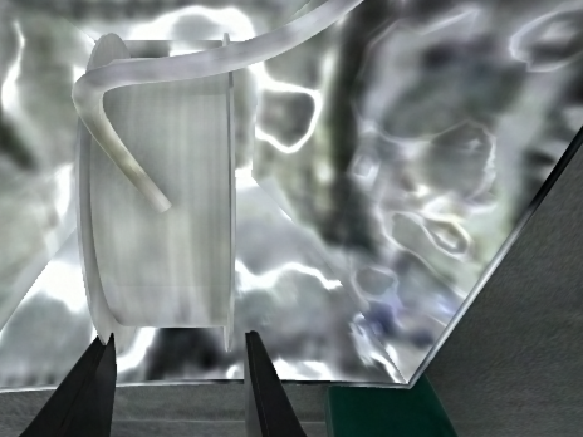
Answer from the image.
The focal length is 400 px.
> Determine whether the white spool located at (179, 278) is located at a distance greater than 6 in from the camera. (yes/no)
No
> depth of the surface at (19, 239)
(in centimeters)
13.1 cm
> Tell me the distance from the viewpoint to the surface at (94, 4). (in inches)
4.0 in
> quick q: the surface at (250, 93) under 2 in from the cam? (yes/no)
No
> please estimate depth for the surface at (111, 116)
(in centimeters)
7.1 cm
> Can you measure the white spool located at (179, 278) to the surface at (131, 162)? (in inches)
1.0 in
